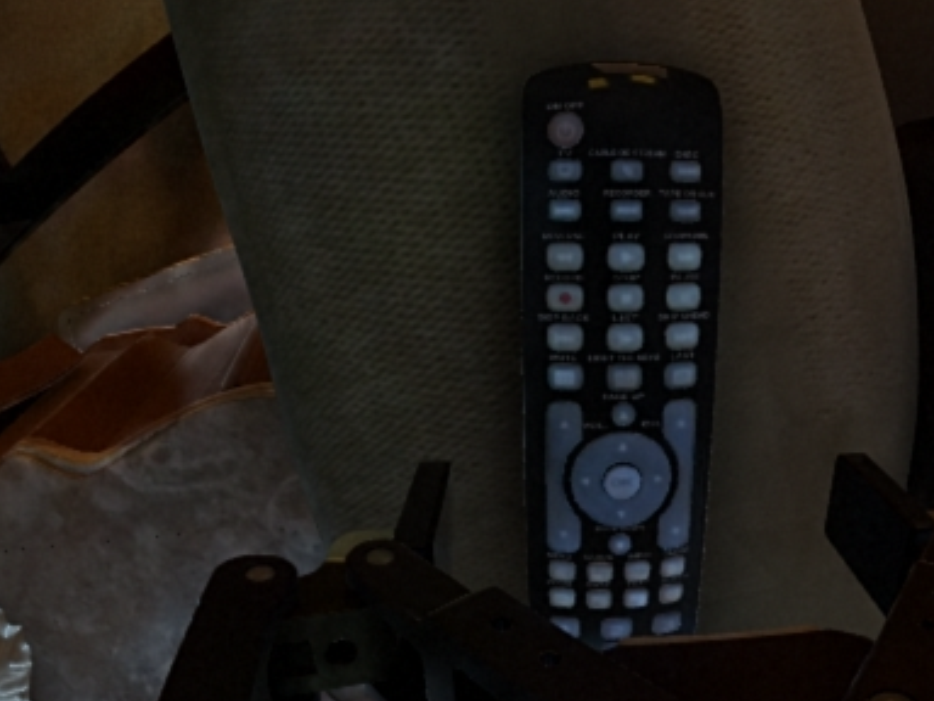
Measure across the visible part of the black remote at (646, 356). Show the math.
Physical size ≈ 4.8 cm
Edge pixels: (523, 356), (717, 356)
Size in the image = 717 − 523 = 194 px
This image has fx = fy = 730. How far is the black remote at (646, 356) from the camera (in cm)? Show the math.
Depth = focal length × physical size / size in the image = 730 × 4.8 / 194 = 18.1 cm
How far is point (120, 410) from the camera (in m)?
0.414
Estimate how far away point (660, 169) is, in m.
0.165
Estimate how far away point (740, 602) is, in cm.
22.8
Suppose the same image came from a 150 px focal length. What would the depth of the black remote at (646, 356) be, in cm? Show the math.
Depth = focal length × physical size / size in the image = 150 × 4.8 / 194 = 3.7 cm
